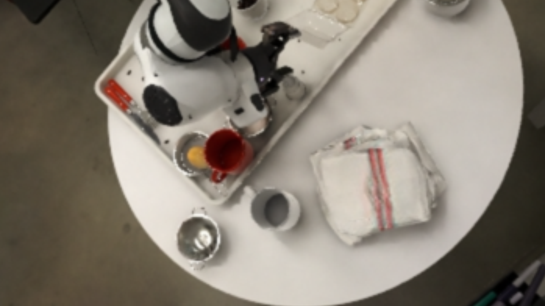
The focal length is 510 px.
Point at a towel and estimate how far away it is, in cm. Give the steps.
Pixel: (372, 195)
Edge pixels: (326, 196), (434, 171)
Span in the image = sqrt((434 - 326)^2 + (196 - 171)^2) = 111 px
True span ≈ 20.7 cm
Distance from the camera = focal length * true span / span in the image = 510 * 20.7 / 111 = 95.1 cm
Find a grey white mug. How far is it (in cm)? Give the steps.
Pixel: (278, 216)
Edge pixels: (250, 207), (299, 210)
Span in the image = sqrt((299 - 250)^2 + (210 - 207)^2) = 49 px
True span ≈ 10.0 cm
Distance from the camera = focal length * true span / span in the image = 510 * 10.0 / 49 = 104.1 cm
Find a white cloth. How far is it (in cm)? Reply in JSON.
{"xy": [402, 133], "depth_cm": 97.6}
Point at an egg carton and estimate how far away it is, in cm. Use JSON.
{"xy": [319, 22], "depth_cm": 107.0}
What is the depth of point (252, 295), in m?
1.066
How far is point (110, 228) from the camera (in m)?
2.014
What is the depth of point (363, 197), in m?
0.953
